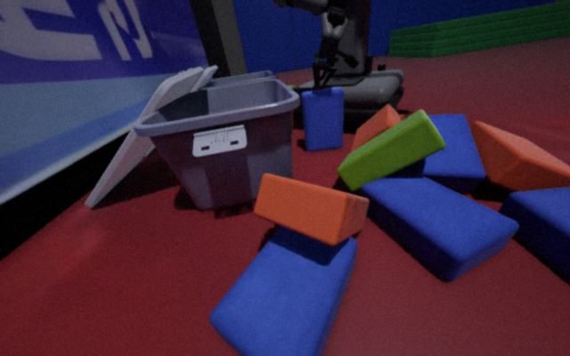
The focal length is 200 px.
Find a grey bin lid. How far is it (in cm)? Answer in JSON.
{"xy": [131, 137], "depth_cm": 54.1}
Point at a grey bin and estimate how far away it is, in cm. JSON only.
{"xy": [217, 157], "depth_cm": 47.3}
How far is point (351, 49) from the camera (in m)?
0.87
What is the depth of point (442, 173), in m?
0.47
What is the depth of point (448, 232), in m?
0.33
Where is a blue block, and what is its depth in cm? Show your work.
Location: (319, 130)
Endpoints: (303, 121), (343, 117)
Size in pixels = √((343 − 303)² + (121 − 117)²) = 40 px
Real size ≈ 15.0 cm
Depth = focal length × real size ÷ size in pixels = 200 × 15.0 ÷ 40 = 75.0 cm
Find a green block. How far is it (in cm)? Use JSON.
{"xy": [419, 133], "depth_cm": 40.0}
